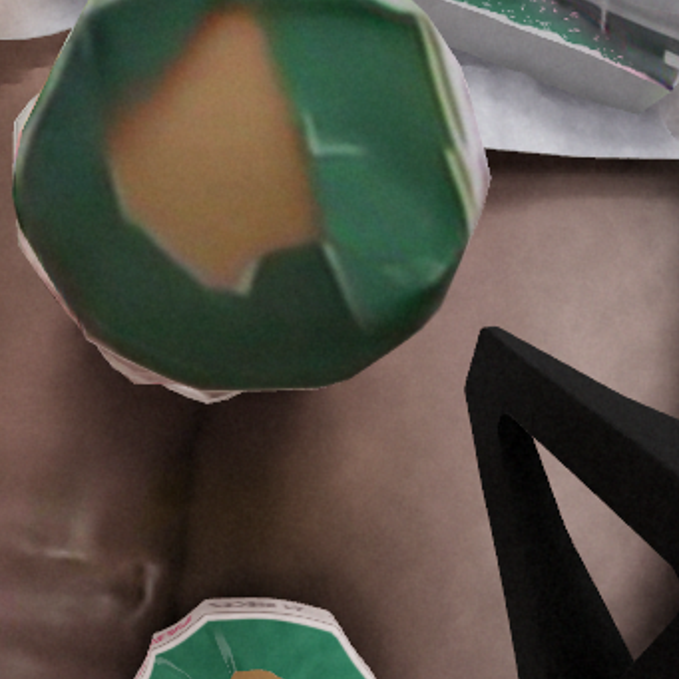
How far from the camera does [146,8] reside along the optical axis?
0.135 metres

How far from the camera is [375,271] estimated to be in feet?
0.463

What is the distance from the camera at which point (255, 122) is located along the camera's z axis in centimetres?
13.9

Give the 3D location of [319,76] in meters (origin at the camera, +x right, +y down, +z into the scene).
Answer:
(-0.003, -0.053, 0.142)

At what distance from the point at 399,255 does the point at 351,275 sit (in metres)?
0.010

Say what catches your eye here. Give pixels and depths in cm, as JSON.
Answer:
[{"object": "round green packet", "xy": [333, 224], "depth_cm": 14.1}]

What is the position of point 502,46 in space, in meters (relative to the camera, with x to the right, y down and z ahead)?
(0.070, -0.114, 0.276)

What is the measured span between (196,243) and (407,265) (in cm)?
4.1

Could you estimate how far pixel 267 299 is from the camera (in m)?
0.137

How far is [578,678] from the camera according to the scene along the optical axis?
97mm

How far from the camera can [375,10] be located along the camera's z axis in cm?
14.4

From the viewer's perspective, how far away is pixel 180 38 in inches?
5.36

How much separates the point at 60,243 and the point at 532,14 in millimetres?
213

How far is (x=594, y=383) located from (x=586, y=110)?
0.234 metres

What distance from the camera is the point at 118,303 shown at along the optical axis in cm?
13.1
